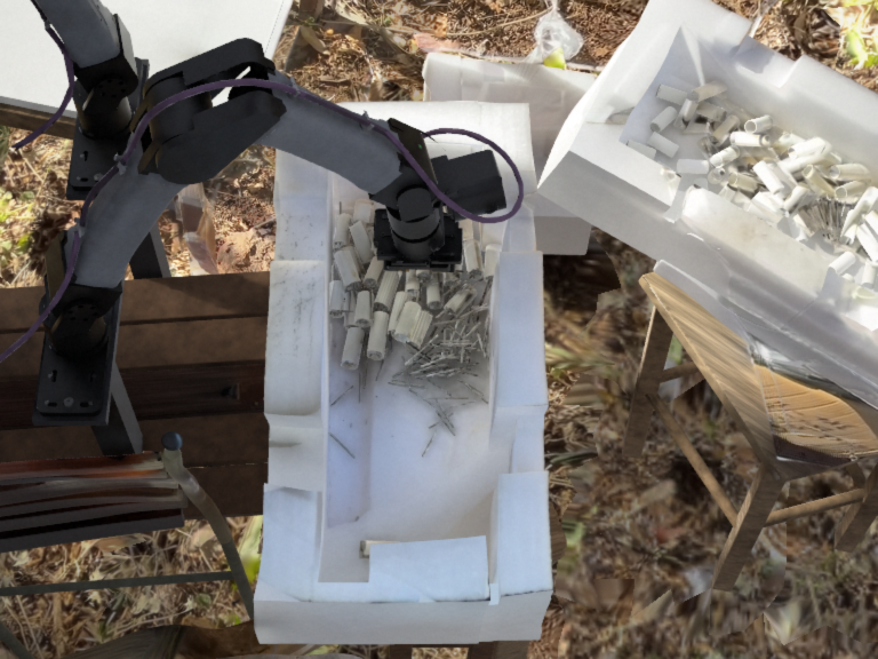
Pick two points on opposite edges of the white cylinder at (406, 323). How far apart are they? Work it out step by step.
Actual size ≈ 5.0 cm
Edges: (400, 341), (414, 302)
Apparent size = √((414 − 400)² + (341 − 302)²) = 41 px
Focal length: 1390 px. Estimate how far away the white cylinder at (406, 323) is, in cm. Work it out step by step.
Depth = focal length × actual size / apparent size = 1390 × 5.0 / 41 = 169.5 cm
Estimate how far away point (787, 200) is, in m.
2.064
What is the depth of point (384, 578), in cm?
138.8
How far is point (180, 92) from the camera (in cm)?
128.0
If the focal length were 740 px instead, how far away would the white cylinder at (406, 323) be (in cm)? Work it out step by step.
Depth = focal length × actual size / apparent size = 740 × 5.0 / 41 = 90.2 cm
